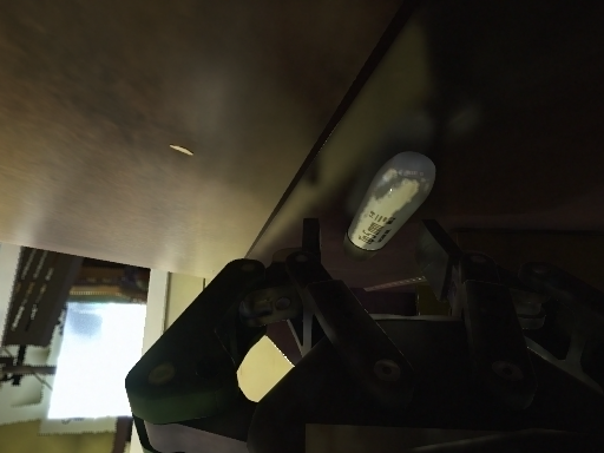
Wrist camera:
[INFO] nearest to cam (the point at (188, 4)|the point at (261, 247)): the point at (188, 4)
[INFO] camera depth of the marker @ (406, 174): 11.1 centimetres
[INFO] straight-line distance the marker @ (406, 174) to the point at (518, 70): 3.9 centimetres
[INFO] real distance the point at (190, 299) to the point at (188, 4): 93.7 centimetres
